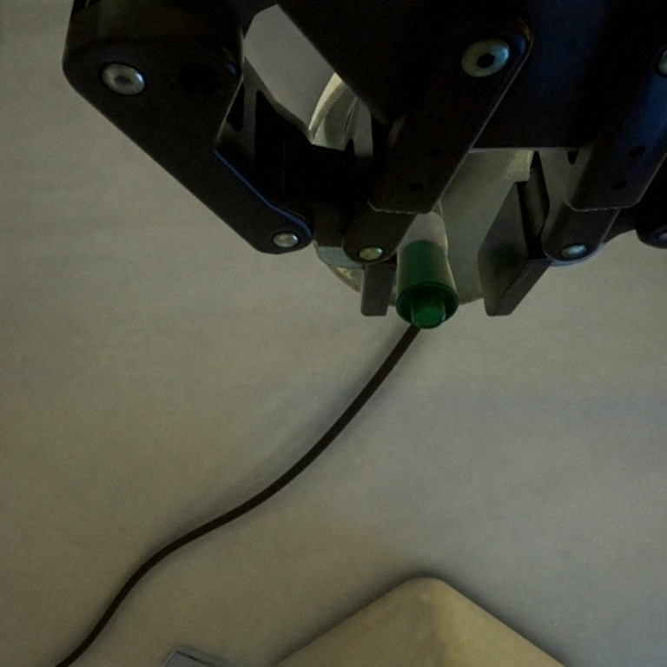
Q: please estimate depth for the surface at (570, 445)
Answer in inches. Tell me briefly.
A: Maybe 14 inches.
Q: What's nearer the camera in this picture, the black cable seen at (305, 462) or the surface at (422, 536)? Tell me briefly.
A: the black cable seen at (305, 462)
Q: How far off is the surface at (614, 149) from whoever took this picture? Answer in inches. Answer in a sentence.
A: The surface at (614, 149) sits about 4 inches away.
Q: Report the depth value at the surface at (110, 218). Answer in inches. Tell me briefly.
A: 11 inches, roughly.
